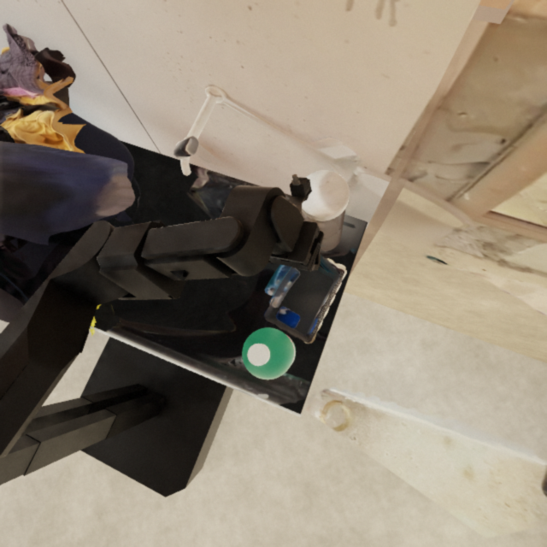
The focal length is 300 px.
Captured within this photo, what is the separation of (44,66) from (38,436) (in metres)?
0.81

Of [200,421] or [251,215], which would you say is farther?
[200,421]

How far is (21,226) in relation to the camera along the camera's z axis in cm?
60.2

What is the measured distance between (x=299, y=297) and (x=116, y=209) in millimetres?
437

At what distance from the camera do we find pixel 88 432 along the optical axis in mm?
851

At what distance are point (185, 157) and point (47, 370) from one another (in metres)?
0.37

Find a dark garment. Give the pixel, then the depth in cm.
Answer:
(32, 230), 60.6 cm

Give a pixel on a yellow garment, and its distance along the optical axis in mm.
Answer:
(44, 133), 609 mm

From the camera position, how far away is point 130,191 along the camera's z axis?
0.61m

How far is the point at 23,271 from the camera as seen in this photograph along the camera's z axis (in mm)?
658

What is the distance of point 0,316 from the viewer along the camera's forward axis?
683 mm

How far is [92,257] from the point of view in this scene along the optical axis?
1.400 feet

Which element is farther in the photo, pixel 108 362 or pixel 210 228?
pixel 108 362

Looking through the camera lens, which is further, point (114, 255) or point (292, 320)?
point (292, 320)

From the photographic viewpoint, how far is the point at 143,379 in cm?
133.2

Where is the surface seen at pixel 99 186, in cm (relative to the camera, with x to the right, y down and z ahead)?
(-35.7, -17.8, 61.3)

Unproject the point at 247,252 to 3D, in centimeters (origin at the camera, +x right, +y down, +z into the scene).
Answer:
(-3.0, -2.4, 34.8)

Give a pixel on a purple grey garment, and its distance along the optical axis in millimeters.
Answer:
(23, 65), 585 millimeters

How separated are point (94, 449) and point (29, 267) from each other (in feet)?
3.35

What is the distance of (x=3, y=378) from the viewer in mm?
372
